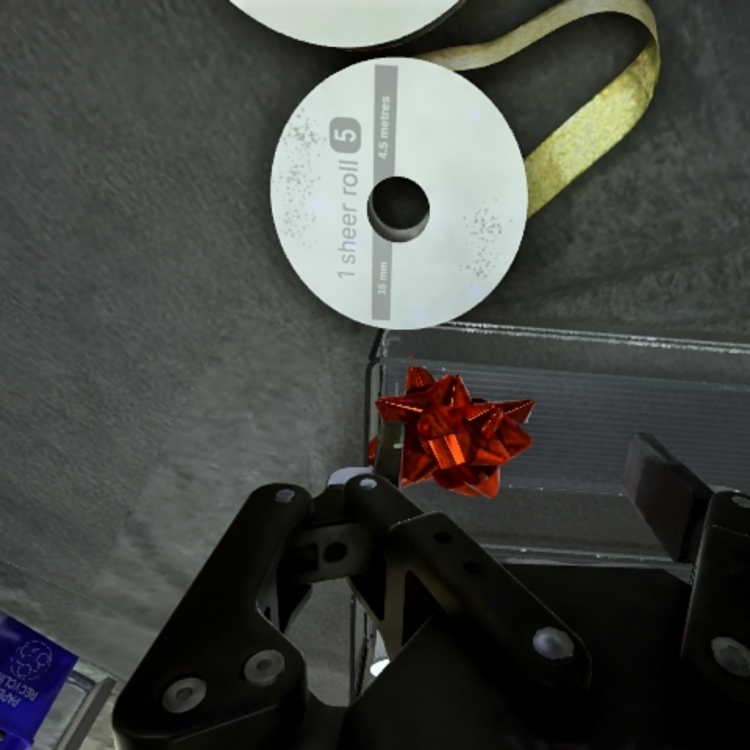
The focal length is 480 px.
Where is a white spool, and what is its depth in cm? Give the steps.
Position in the image: (450, 125)
Endpoints: (276, 230), (637, 120)
Apparent size = sqrt((637 - 276)^2 + (230 - 120)^2) = 377 px
Actual size: about 12.0 cm
Distance = focal length * actual size / apparent size = 480 * 12.0 / 377 = 15.3 cm
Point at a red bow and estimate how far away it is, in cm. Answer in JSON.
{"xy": [485, 441], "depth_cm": 18.2}
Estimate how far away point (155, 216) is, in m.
0.177
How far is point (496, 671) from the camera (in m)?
0.069
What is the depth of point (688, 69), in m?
0.150
